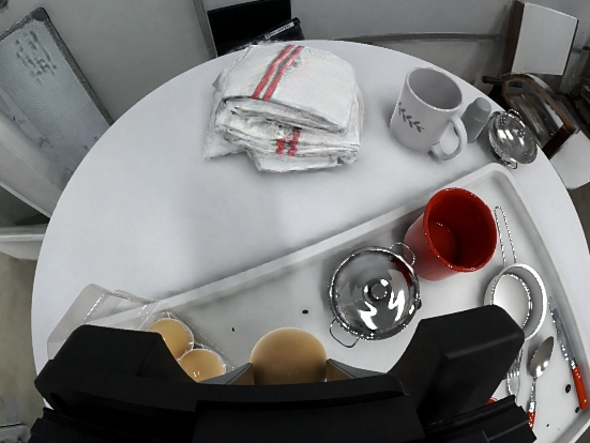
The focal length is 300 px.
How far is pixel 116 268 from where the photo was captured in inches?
13.64

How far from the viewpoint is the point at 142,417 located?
0.120 feet

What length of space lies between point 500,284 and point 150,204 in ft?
1.59

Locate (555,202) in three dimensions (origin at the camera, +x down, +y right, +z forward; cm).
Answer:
(-2.2, 44.1, 37.4)

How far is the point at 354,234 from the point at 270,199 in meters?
0.12

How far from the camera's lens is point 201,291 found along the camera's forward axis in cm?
30.7

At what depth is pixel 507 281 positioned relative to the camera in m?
0.33

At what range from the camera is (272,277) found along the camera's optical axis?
330 millimetres

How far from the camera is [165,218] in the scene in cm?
37.1

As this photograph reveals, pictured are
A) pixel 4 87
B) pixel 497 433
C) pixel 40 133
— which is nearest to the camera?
pixel 497 433

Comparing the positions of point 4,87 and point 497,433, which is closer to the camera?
point 497,433

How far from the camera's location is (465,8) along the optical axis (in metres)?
0.67

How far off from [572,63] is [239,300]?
156.9 centimetres

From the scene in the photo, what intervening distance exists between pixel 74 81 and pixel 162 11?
12.19 inches

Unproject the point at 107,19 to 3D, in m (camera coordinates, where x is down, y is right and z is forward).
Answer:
(-0.460, -0.427, 0.480)

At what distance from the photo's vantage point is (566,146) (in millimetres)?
802

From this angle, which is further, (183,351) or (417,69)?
(417,69)

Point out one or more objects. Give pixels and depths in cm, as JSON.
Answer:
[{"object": "towel", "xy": [296, 71], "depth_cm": 35.3}, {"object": "spoon", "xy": [547, 344], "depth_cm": 27.7}, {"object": "white folded towels", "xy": [280, 152], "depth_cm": 35.7}, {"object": "red mug", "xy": [458, 232], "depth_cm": 34.0}, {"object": "white mug", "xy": [425, 85], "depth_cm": 36.9}]
